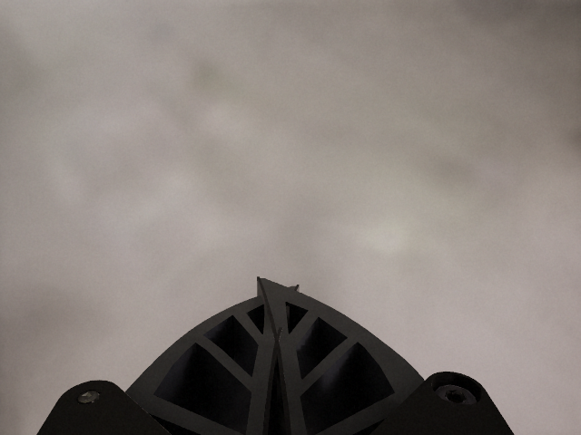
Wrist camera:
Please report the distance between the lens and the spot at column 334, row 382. 8.0 cm.
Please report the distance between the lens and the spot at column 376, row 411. 6.8 cm.
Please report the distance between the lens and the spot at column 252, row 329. 9.1 cm.
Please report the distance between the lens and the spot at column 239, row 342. 9.7 cm.
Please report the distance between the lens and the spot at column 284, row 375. 7.6 cm.
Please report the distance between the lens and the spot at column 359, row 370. 8.6 cm.
